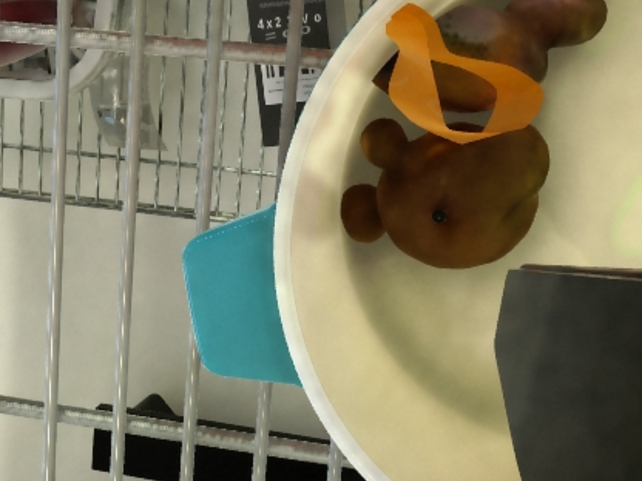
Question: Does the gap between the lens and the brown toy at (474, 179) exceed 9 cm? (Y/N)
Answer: Y

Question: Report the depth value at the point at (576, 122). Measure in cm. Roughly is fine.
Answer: It's roughly 20 cm from the lens.

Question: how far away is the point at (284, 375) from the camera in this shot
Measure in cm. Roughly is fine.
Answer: It's 17 cm away.

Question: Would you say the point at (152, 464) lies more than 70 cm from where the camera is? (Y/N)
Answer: Y

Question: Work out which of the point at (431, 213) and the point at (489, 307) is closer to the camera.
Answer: Should be the point at (431, 213).

